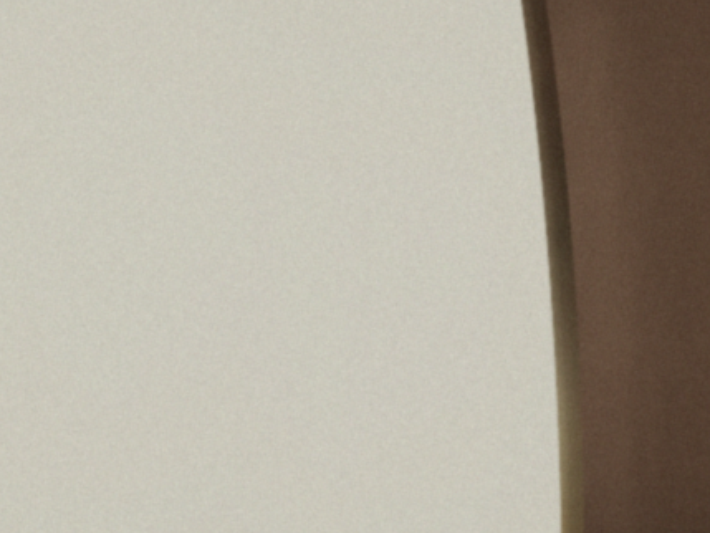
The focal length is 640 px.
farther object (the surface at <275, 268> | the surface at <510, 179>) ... The surface at <510, 179>.
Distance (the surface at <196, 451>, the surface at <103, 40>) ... 3 in.
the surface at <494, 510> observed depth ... 7 in.
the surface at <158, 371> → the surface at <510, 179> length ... 4 in.
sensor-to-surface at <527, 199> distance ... 7 in.
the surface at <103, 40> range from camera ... 5 in.
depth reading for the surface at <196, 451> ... 5 in.
